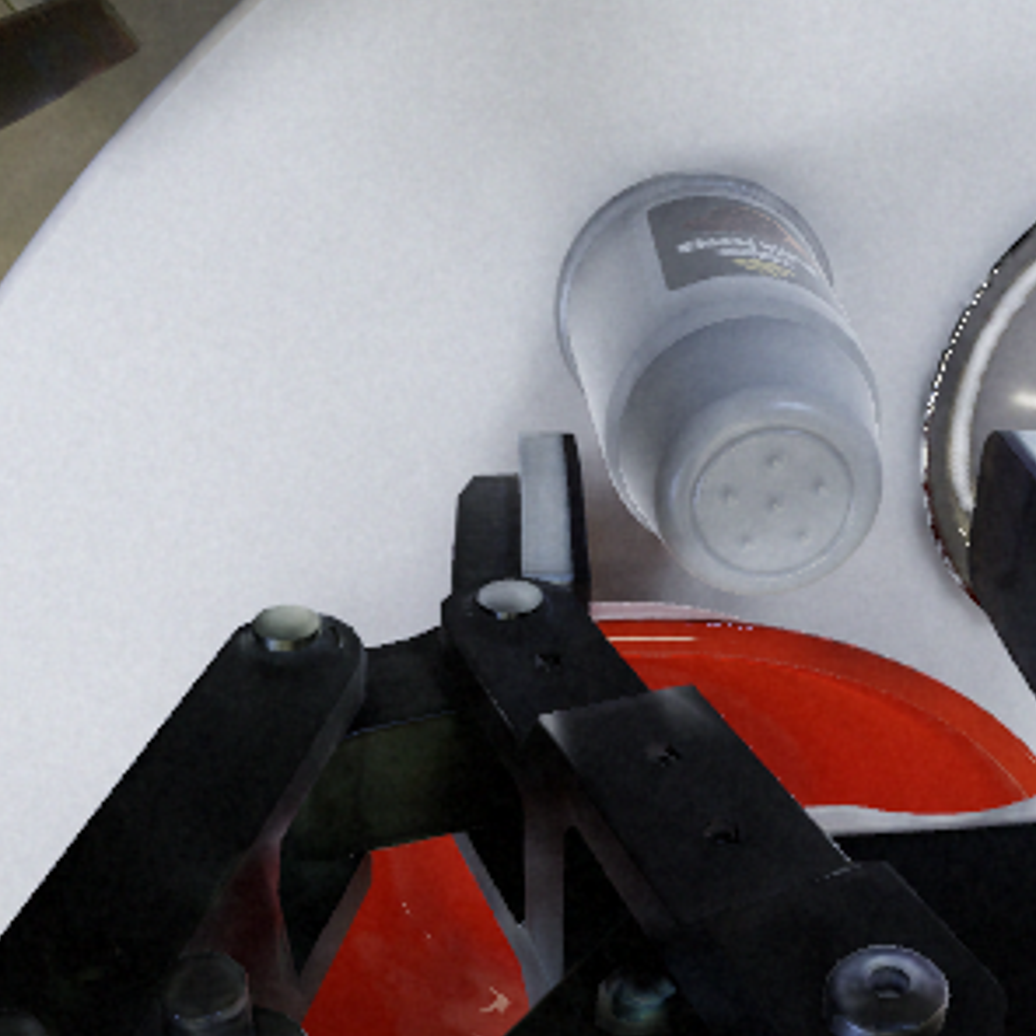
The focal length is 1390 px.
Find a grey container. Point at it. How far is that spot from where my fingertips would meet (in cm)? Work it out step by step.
Where the fingertips would meet: pixel (772, 494), depth ≈ 16.8 cm
Grey container: pixel (698, 292), depth ≈ 17.8 cm
Forward = object depth − fingertip depth = 17.8 − 16.8 = 1.0 cm
Right of the fingertips ≈ -0.8 cm
Down from the fingertips ≈ -2.5 cm
Distance = √(forward² + right² + down²) = √(1.0² + (-0.8)² + (-2.5)²) = 2.8 cm
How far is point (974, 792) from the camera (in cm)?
21.3
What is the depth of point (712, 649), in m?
0.185
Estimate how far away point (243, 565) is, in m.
0.243
